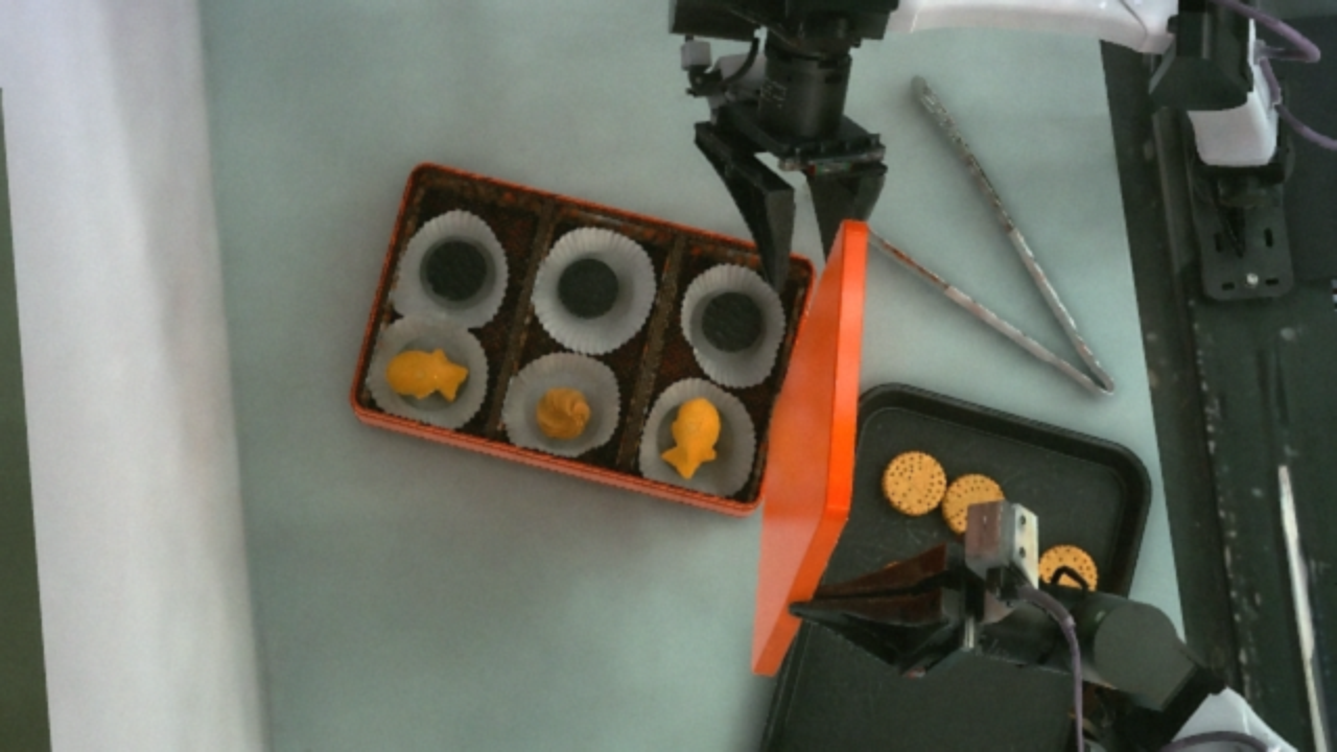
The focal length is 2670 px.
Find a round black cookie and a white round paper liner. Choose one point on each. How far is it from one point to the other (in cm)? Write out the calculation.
Round black cookie: at (466, 276), depth ≈ 205.2 cm
White round paper liner: at (527, 395), depth ≈ 205.3 cm
Gap in the image plane ≈ 10.3 cm
Depth gap = 205.3 − 205.2 = 0.1 cm
Total distance = √(gap in the image plane² + depth gap²) = √(10.3² + 0.1²) = 10.3 cm
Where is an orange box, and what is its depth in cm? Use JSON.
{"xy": [657, 487], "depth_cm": 200.0}
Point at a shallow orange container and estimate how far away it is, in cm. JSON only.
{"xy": [801, 508], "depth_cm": 169.5}
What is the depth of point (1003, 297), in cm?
208.9
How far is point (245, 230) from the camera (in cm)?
206.5
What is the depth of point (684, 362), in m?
2.067
